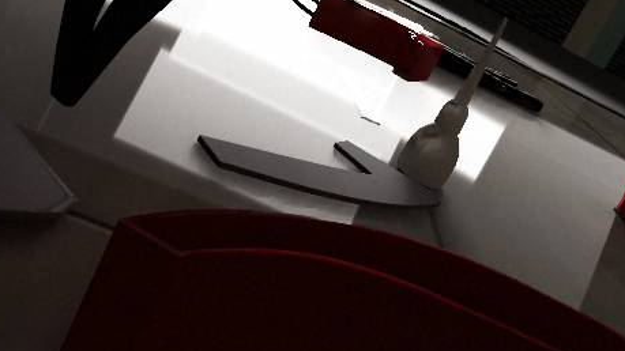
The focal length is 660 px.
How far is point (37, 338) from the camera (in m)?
0.158
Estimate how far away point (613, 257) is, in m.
0.455
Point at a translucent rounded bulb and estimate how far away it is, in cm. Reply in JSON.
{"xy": [424, 158], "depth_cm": 39.0}
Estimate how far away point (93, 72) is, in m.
0.222
